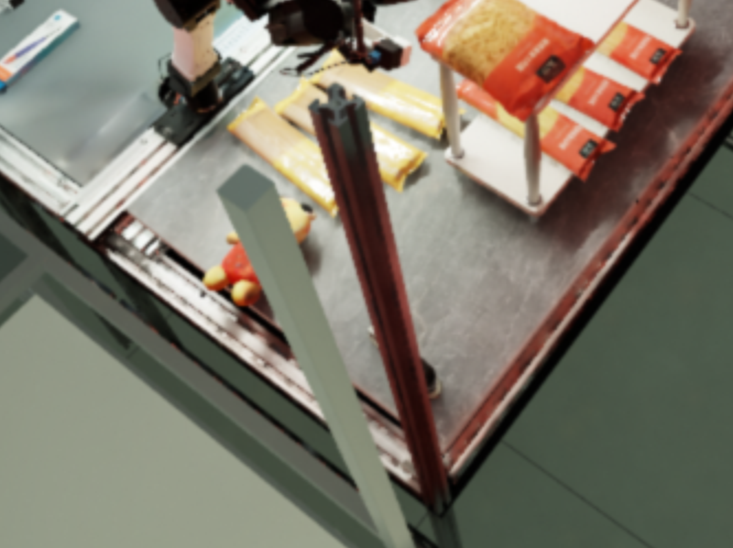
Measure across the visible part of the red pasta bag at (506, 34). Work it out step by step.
Physical size ~ 14.1 cm
Endpoints: (472, 81), (528, 6)
Size in the image = sqrt((528 - 472)**2 + (81 - 6)**2) = 94 px
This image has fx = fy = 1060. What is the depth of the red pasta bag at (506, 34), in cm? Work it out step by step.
Distance from the camera = focal length * physical size / size in the image = 1060 * 14.1 / 94 = 159.0 cm
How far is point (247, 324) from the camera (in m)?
1.750
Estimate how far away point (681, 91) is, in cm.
192.2
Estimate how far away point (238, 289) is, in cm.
166.1
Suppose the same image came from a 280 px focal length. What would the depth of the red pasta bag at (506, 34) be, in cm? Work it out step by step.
Distance from the camera = focal length * physical size / size in the image = 280 * 14.1 / 94 = 42.0 cm
